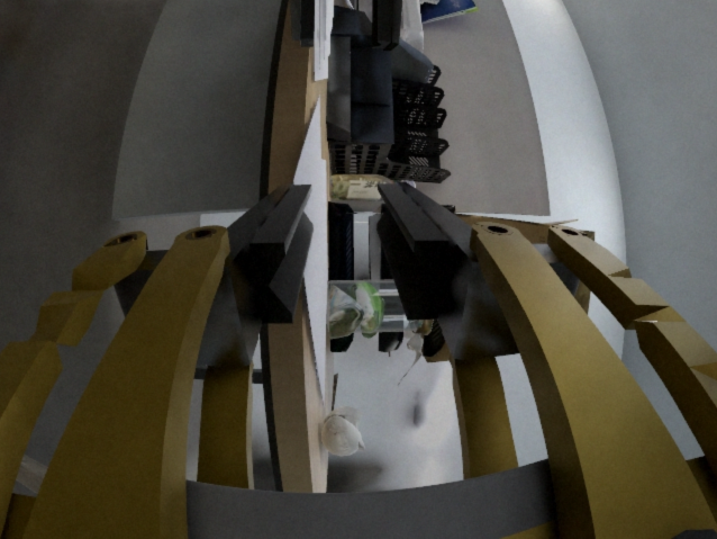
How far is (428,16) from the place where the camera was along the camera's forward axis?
80.8 centimetres

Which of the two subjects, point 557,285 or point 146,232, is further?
point 146,232

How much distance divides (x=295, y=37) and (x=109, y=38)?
3.530ft

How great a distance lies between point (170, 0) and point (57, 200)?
3.221 feet

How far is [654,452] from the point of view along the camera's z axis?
0.48 inches

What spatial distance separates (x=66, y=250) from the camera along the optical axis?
59.4 centimetres

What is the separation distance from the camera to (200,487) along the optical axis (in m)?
0.02

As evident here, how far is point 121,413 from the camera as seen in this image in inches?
0.65

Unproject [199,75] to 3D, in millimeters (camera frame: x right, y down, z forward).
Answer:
(-526, -639, 813)

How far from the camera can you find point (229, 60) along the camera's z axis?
2.688 ft

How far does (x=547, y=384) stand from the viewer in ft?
0.07

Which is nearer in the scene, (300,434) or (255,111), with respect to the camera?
(300,434)

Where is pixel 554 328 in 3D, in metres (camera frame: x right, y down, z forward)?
(0.019, 0.006, 0.027)

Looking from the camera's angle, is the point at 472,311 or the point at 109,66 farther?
the point at 109,66

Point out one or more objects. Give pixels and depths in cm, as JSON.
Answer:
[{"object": "snack bag", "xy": [353, 317], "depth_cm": 54.2}]

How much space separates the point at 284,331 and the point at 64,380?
0.84 m

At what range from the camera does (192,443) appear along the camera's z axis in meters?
1.24

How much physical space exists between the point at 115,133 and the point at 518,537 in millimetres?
1194
